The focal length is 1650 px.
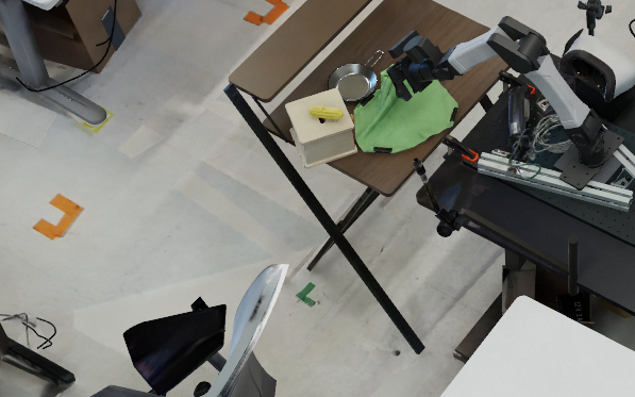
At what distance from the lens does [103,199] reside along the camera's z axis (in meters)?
5.354

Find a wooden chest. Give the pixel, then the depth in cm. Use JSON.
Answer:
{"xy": [305, 131], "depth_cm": 435.2}

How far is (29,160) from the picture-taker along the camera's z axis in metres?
5.500

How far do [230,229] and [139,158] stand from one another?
17.72 inches

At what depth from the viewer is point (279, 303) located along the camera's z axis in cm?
501.2

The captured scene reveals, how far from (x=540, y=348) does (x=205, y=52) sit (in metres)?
2.156

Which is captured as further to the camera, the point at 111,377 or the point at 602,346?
the point at 111,377

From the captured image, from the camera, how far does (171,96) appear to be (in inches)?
220.41

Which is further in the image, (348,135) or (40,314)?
(40,314)

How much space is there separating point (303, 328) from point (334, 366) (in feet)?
0.557

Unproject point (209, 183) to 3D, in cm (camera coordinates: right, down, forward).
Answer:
(-35.0, -4.8, 534.0)

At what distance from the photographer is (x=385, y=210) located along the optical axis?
5.183m

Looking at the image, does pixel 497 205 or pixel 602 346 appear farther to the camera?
pixel 497 205

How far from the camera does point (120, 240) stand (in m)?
5.241

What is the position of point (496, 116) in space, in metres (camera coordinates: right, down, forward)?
(0.475, -0.218, 4.389)

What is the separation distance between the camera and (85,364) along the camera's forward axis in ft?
16.282

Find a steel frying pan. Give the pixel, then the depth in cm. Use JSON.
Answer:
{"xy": [357, 80], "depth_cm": 458.7}

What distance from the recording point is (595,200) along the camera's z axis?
415.0 centimetres

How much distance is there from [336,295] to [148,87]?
1118 millimetres
